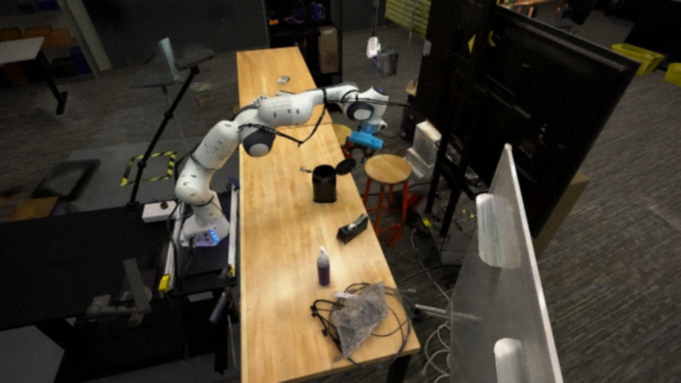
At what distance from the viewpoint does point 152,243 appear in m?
1.53

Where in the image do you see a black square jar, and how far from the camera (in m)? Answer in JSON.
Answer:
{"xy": [323, 179], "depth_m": 1.574}

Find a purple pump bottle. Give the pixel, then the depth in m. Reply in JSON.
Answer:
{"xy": [320, 264], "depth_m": 1.210}

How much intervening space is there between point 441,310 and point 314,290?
3.906 ft

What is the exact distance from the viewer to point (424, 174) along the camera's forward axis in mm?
3144

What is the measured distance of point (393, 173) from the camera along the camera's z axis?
2.34 m

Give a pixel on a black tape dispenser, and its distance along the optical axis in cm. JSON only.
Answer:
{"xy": [355, 228], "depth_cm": 148.4}

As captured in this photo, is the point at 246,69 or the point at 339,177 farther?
the point at 246,69

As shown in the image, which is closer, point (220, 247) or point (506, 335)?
point (506, 335)

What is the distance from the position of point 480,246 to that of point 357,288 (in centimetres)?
48.2

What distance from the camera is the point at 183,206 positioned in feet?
5.52

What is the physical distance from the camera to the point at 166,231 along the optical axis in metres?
1.59

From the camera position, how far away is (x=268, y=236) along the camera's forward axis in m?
1.50

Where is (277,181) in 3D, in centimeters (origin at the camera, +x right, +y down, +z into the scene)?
(-33.2, -5.4, 178.8)

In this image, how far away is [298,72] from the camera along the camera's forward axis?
285.5 centimetres

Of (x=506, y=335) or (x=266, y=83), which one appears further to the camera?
(x=266, y=83)

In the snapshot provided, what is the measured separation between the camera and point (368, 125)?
1.35 meters

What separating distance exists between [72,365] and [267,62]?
255.5cm

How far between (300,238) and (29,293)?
1.09 m

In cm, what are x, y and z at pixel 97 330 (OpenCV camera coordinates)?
(-139.1, 79.3, 192.3)

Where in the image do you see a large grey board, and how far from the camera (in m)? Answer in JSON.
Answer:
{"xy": [489, 331], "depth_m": 1.192}

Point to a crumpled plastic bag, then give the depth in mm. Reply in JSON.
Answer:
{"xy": [371, 315], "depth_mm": 1153}
